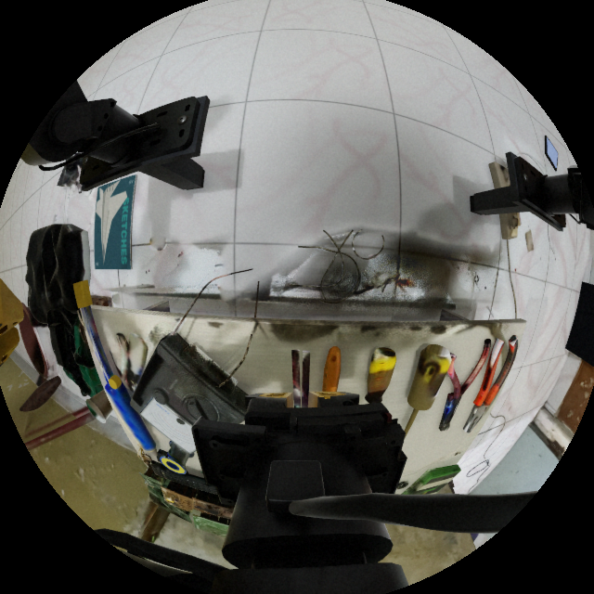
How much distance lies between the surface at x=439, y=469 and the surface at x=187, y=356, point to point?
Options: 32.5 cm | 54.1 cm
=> 54.1 cm
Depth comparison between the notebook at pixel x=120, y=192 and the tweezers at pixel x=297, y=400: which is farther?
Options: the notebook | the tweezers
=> the notebook
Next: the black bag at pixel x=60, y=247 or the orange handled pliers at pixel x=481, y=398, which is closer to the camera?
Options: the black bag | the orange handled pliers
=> the orange handled pliers
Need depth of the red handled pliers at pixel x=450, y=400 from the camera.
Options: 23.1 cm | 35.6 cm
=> 23.1 cm
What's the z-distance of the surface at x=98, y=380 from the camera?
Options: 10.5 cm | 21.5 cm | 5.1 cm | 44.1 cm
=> 44.1 cm
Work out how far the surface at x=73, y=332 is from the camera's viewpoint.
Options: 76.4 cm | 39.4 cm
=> 39.4 cm
